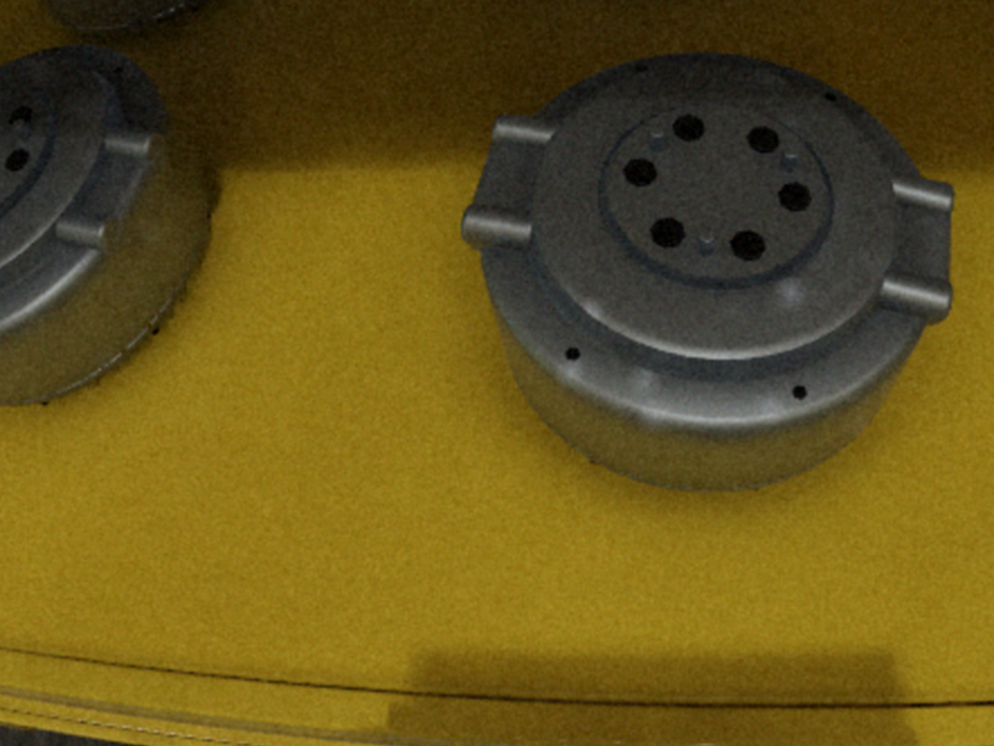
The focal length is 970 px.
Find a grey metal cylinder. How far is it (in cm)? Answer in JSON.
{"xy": [696, 232], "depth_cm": 17.6}
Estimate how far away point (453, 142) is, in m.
0.244
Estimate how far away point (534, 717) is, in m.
0.190
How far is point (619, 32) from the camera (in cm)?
25.7
